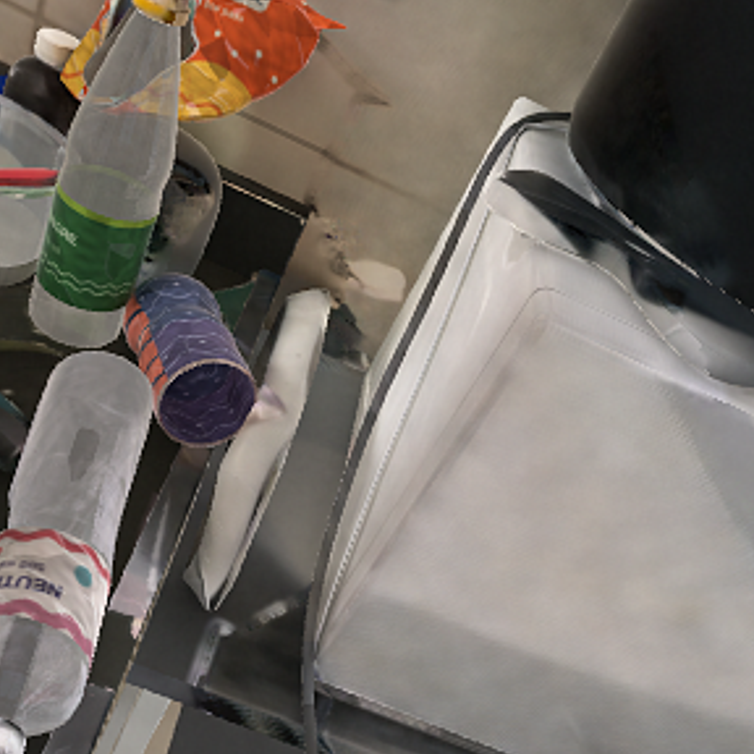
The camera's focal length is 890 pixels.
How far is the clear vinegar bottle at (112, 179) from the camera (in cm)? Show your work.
Actual span: about 21.3 cm
Edges: (71, 345), (152, 21)
Span in pixels = sqrt((152 - 71)^2 + (345 - 21)^2) = 334 px
Depth = focal length * actual span / span in pixels = 890 * 21.3 / 334 = 56.8 cm
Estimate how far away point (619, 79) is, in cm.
50.1
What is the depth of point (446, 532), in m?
0.453
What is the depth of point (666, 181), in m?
0.469
